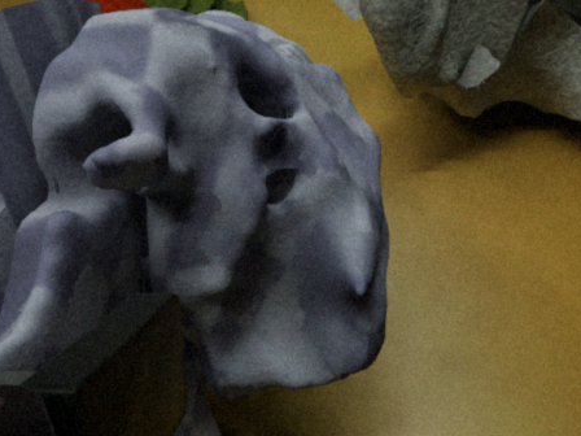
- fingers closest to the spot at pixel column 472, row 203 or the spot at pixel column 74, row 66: The spot at pixel column 74, row 66.
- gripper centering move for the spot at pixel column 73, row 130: 2.8 inches left, 1.5 inches up.
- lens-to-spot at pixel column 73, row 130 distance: 5.8 inches.
